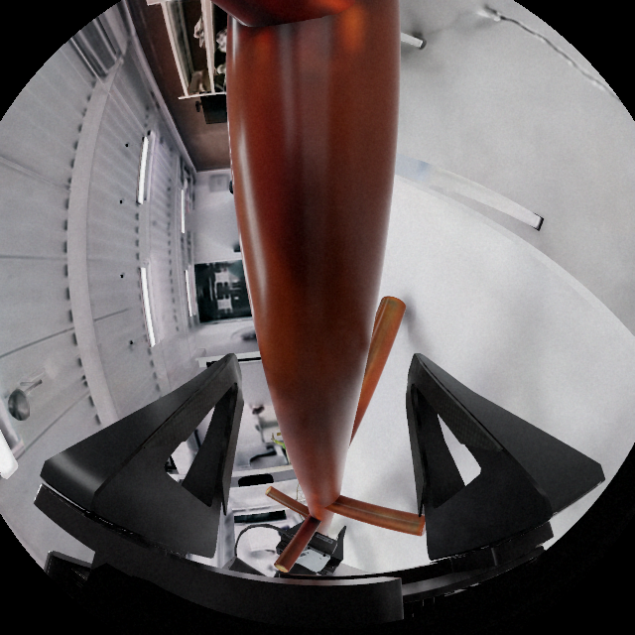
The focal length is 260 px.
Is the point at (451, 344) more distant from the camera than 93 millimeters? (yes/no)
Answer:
Yes
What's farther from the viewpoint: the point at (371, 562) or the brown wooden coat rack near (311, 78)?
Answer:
The point at (371, 562)
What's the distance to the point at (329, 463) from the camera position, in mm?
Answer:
106 millimeters
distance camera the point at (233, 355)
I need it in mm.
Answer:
97 millimeters
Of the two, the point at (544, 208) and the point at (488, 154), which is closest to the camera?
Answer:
The point at (544, 208)
